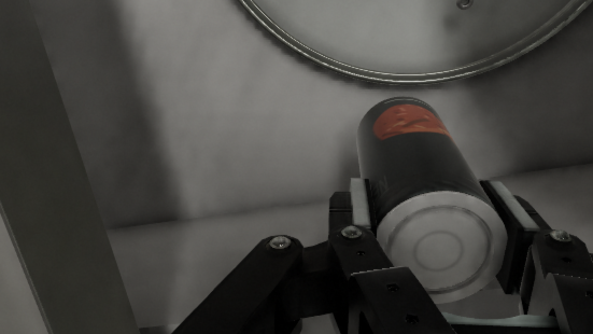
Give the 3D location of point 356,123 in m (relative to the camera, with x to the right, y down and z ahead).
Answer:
(0.037, -0.027, 0.291)

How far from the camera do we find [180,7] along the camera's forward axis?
0.921 feet

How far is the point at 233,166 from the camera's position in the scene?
308mm

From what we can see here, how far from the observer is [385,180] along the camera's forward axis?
149 millimetres

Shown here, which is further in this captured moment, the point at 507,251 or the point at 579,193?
the point at 579,193

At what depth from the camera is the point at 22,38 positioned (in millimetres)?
128

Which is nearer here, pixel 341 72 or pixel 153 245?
pixel 341 72

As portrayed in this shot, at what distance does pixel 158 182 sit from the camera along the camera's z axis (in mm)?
317

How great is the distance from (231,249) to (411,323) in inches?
7.44

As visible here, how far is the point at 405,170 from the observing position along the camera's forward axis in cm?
14.5

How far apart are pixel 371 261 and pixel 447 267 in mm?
41

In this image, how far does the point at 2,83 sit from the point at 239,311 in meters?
0.082

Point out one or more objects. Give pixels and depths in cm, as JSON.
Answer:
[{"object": "small black spice jar", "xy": [387, 158], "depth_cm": 15.9}]

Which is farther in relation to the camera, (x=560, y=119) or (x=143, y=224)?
(x=143, y=224)

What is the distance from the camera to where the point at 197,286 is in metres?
0.231

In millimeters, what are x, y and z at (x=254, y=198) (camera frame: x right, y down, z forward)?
(-28, 21, 313)

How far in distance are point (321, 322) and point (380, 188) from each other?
0.077 m

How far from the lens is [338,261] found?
0.366 ft
